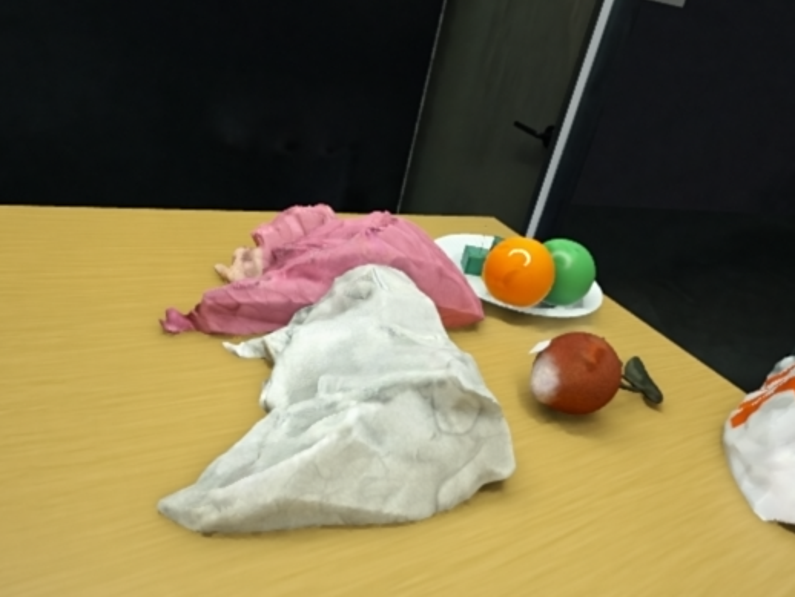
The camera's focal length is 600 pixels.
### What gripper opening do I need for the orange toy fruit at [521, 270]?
Roughly 0.077 m.

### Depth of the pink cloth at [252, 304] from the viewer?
Roughly 0.512 m.

